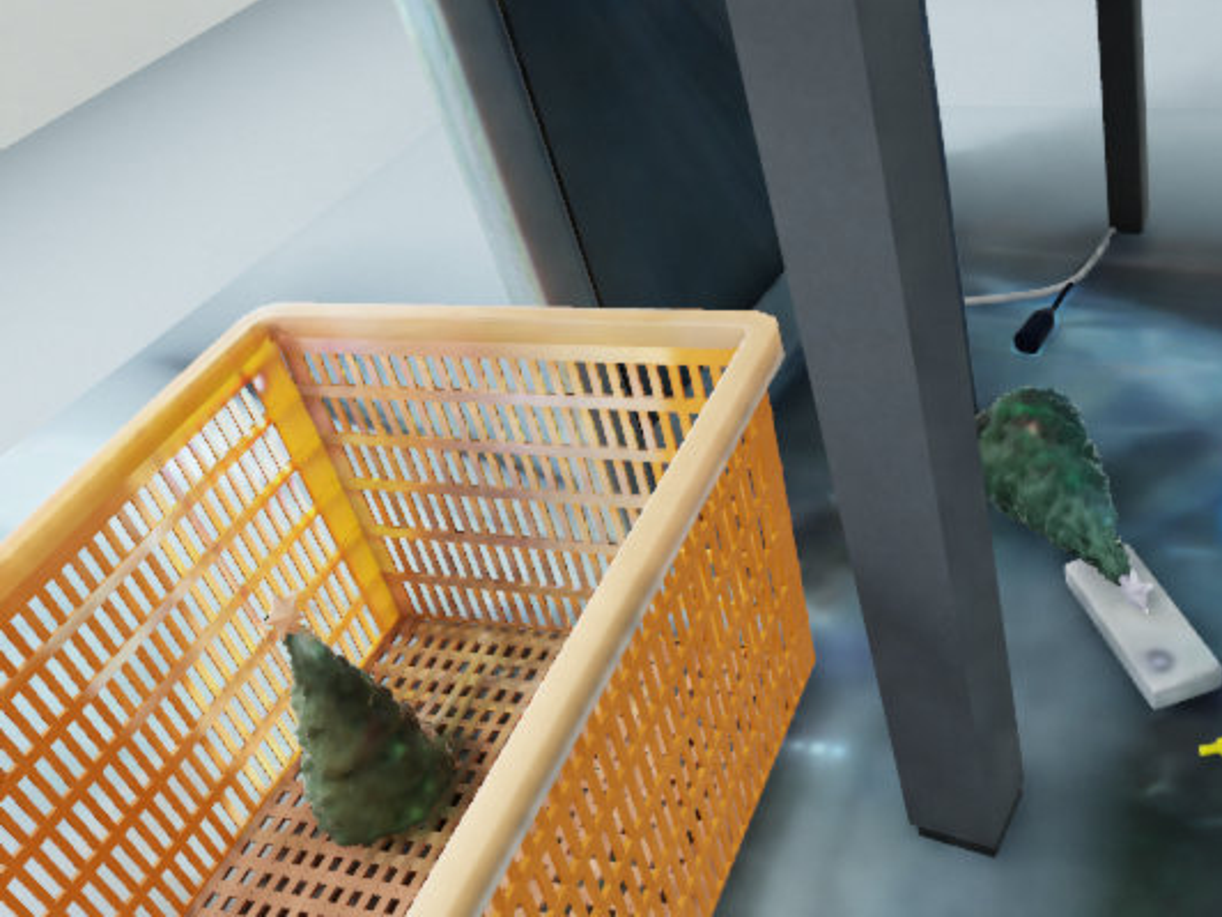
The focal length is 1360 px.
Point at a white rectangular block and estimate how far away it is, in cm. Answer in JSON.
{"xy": [1149, 656], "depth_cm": 89.8}
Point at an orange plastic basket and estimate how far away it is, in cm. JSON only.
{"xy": [536, 805], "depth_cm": 58.0}
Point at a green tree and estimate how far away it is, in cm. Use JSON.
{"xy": [357, 800], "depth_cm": 90.5}
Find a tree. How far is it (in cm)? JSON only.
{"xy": [1039, 490], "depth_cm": 99.0}
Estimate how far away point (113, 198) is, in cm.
205.3
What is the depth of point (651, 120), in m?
1.06
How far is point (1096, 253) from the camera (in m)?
1.32
